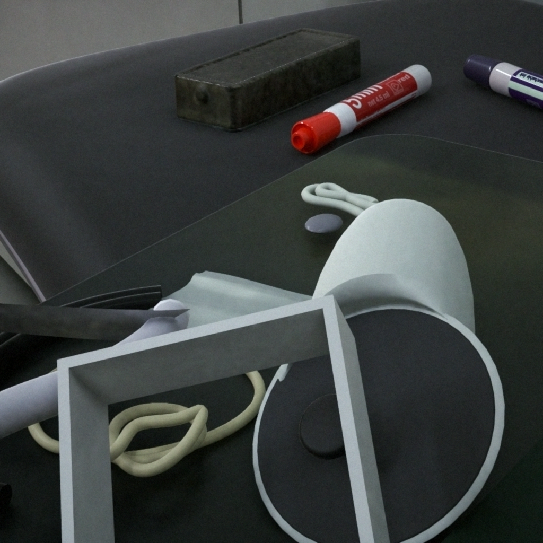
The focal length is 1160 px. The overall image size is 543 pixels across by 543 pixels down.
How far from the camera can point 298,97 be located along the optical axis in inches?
27.14

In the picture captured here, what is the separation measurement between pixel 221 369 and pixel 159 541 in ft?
0.139

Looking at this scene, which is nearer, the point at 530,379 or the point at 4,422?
the point at 4,422

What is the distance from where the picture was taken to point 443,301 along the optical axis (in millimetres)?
241

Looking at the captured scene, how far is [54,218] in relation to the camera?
55.5 centimetres

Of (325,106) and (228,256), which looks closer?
(228,256)

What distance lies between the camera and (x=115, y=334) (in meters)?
0.283

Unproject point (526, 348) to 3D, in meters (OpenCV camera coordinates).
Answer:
(0.065, 0.020, 0.295)

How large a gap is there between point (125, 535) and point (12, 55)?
4.241 feet

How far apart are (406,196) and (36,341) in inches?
5.66

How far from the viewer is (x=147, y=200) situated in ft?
1.853

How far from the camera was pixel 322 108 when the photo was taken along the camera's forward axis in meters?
0.689

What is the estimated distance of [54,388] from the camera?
24.3 centimetres

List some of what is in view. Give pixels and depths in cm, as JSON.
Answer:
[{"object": "whiteboard eraser", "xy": [276, 76], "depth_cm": 66.9}, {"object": "purple marker", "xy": [501, 80], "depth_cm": 68.1}, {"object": "red marker", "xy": [415, 78], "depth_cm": 68.4}, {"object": "white cylinder", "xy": [383, 422], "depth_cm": 23.2}]

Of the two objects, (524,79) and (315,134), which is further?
(524,79)

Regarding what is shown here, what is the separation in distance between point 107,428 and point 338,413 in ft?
0.143

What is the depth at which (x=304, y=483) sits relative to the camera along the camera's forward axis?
9.22 inches

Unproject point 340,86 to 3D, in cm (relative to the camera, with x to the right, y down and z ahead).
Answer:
(4.3, -11.5, 72.1)
